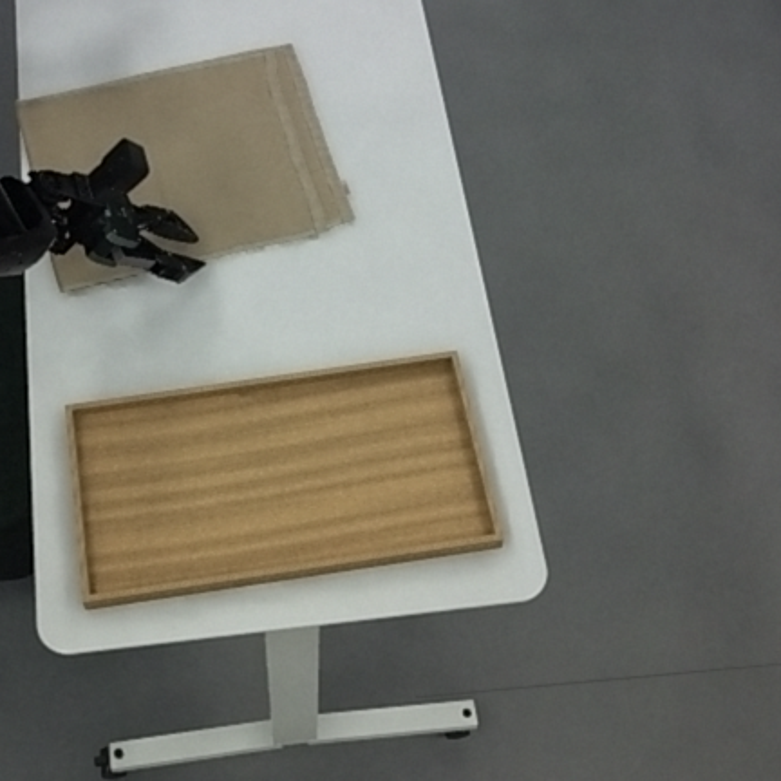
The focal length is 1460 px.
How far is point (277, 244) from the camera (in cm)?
193.6
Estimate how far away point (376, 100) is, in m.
2.059
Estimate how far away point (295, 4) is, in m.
2.150
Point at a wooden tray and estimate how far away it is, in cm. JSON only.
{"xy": [246, 577], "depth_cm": 167.5}
